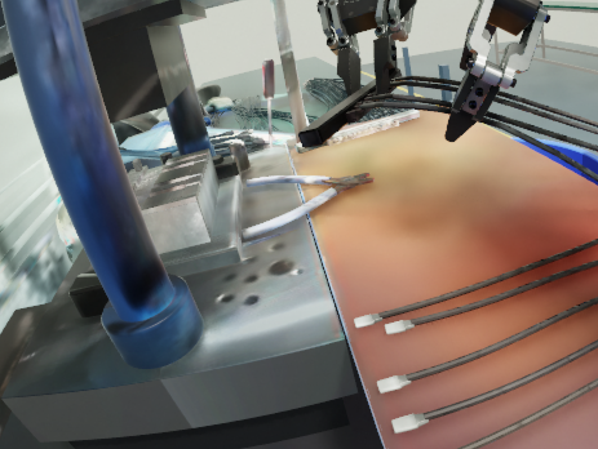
Let me know how far beyond point column 200, row 270 point column 175, row 160 sits along the viewing direction. In m, please. Answer in a sentence.
=> Behind point column 200, row 270, at a greater camera distance, sits point column 175, row 160, by 0.111 m.
What's the camera's distance to point column 459, row 107, in m? Answer in a sentence.
=> Looking through the camera, point column 459, row 107 is about 0.235 m away.
Need depth of the metal bar near column 300, row 111 from the camera. In m, please. Answer in a sentence.
=> Along the camera's viewing axis, the metal bar near column 300, row 111 is 0.576 m out.
Which of point column 288, row 43 or the black bar near column 349, row 111 is the shorter distance from the camera? Answer in a sentence.
=> Of point column 288, row 43 and the black bar near column 349, row 111, nearest the camera position is the black bar near column 349, row 111.
